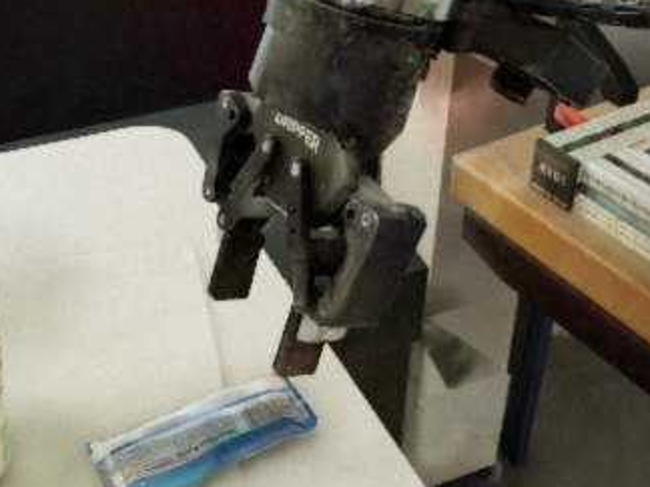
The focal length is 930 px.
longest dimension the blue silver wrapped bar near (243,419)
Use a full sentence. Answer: Tip to tip, the blue silver wrapped bar near (243,419) measures about 4.5 in.
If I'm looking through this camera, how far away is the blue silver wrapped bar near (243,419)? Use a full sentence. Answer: The camera sees the blue silver wrapped bar near (243,419) at a depth of 19.2 in.
